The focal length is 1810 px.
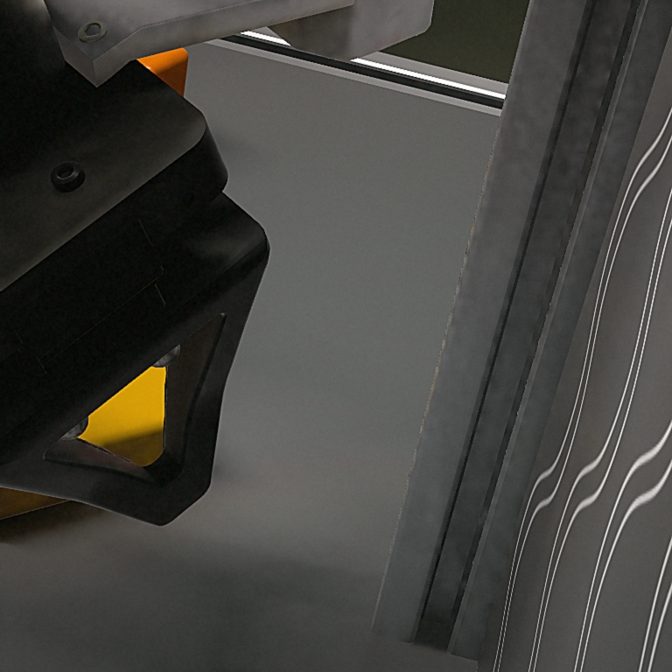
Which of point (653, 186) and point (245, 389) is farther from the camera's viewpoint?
point (245, 389)

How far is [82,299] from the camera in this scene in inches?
11.71

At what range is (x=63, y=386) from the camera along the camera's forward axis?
30.5 cm

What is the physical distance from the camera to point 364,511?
467mm

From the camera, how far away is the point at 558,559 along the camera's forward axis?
0.330 m

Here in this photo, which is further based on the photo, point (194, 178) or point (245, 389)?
point (245, 389)

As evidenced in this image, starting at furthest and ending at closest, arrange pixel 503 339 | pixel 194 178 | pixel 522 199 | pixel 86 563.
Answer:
pixel 86 563, pixel 503 339, pixel 522 199, pixel 194 178

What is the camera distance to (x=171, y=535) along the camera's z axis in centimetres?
44.9

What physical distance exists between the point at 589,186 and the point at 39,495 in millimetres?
167

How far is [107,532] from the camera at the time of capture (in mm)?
446

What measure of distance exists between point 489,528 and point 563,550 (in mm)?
81

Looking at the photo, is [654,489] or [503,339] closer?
[654,489]

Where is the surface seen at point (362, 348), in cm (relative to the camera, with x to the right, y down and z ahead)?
(0.8, 0.4, 51.9)

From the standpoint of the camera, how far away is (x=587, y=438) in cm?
32.5

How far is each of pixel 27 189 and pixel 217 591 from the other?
6.54 inches

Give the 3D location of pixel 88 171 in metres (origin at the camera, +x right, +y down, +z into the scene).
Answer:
(-0.040, -0.027, 0.296)

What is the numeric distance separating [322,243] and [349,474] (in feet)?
0.334

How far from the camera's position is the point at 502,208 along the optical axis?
1.171 ft

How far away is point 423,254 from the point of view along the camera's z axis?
55.9 centimetres

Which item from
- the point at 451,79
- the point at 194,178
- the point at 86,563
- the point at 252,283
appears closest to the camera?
the point at 194,178

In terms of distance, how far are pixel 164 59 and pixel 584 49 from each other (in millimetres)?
237

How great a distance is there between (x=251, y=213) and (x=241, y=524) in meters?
0.136

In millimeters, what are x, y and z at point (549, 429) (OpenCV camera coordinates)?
(45, 20, 381)
